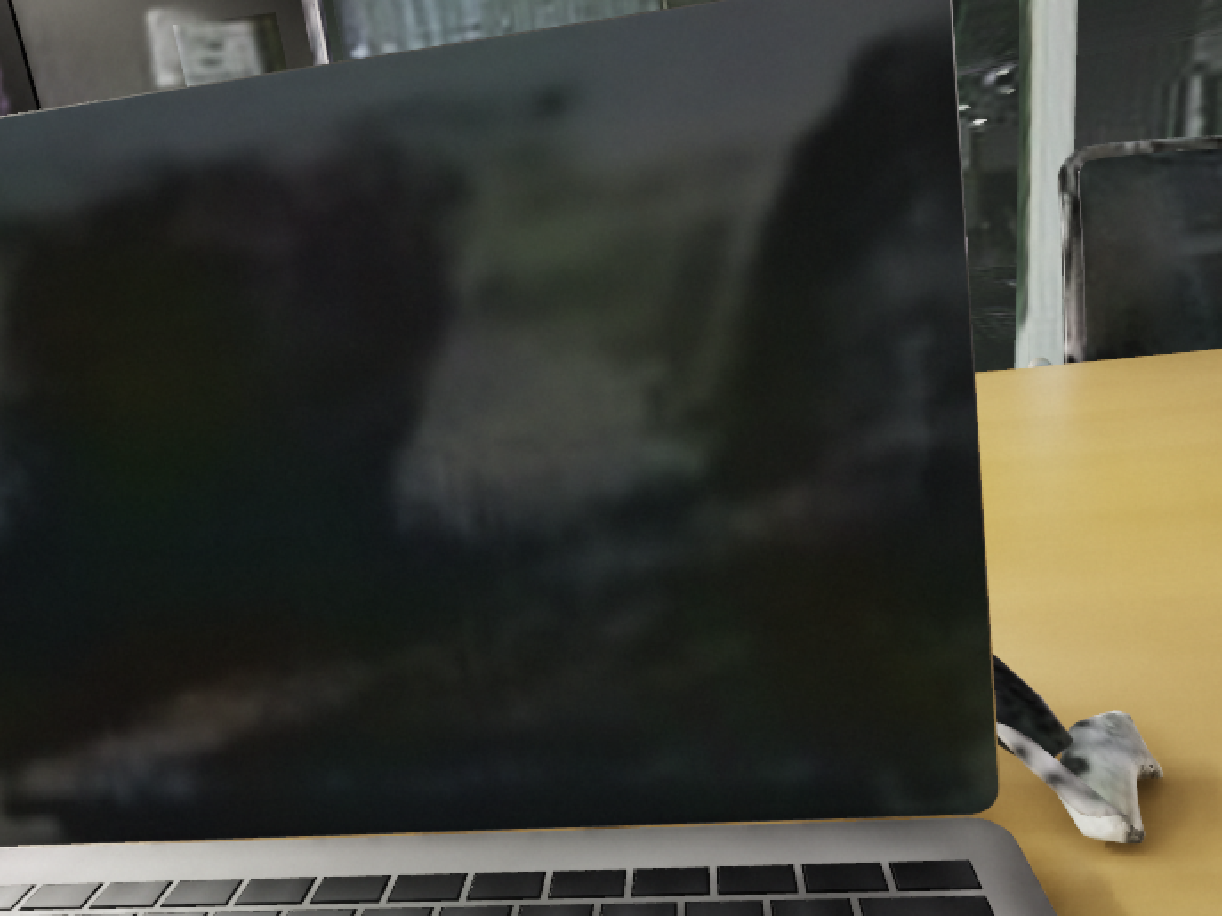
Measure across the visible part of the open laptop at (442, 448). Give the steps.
Actual size ≈ 21.3 cm
Endpoints: (418, 48), (466, 832)
Size in the image = √((466 - 418)² + (832 - 48)²) = 785 px
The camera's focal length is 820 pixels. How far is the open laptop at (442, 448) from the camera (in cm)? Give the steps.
Distance = focal length · actual size / size in the image = 820 · 21.3 / 785 = 22.2 cm
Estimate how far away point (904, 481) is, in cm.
20.8
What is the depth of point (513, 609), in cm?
22.4
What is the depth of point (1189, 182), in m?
0.871
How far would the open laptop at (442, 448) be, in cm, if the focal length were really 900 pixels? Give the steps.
Distance = focal length · actual size / size in the image = 900 · 21.3 / 785 = 24.4 cm
